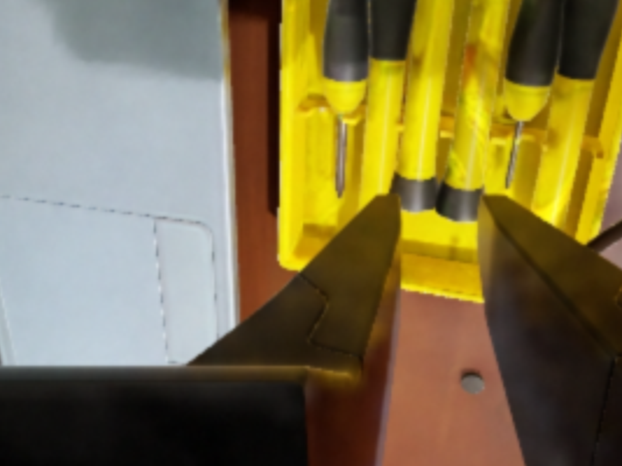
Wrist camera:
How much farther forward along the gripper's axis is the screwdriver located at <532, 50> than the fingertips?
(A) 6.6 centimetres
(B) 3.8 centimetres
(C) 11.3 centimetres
(B)
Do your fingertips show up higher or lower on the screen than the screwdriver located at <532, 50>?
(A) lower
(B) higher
(A)
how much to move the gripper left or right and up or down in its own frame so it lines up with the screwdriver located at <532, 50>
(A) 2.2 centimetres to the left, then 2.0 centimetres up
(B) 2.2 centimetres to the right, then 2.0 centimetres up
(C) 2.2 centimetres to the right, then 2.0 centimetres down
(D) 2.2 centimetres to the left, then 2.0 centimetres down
(B)
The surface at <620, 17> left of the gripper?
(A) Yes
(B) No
(B)
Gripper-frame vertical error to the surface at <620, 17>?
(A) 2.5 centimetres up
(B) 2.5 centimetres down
(A)
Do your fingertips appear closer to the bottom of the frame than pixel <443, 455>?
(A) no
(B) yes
(A)
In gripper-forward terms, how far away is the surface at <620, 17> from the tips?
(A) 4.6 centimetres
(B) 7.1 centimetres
(A)
